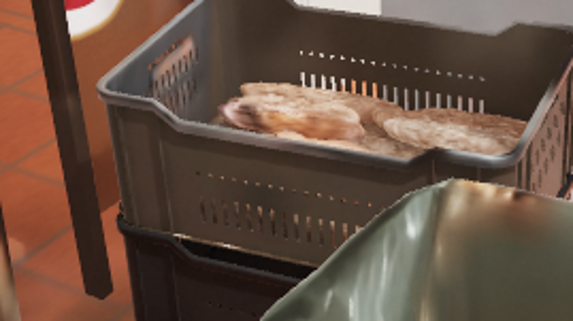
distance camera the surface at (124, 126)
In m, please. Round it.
around 1.7 meters
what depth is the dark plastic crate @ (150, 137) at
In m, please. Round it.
around 1.7 meters
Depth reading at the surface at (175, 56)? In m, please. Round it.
around 1.9 meters
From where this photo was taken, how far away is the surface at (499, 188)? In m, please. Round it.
around 1.4 meters
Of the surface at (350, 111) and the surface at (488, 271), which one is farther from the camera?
the surface at (350, 111)
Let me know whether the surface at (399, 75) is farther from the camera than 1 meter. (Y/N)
Y
